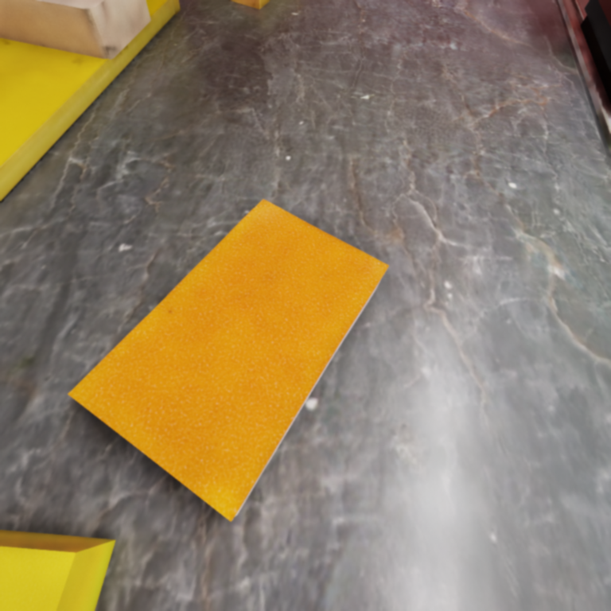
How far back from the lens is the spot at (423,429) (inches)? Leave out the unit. 5.5
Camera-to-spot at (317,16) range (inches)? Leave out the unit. 12.4
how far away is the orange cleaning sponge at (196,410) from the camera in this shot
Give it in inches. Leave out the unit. 4.5
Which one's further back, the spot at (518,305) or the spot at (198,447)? spot at (518,305)
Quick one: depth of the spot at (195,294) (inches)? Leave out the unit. 5.4
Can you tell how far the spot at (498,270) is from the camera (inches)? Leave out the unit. 7.2
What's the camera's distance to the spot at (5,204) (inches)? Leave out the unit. 7.0
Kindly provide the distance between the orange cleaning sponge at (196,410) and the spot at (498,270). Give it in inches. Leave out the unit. 6.6
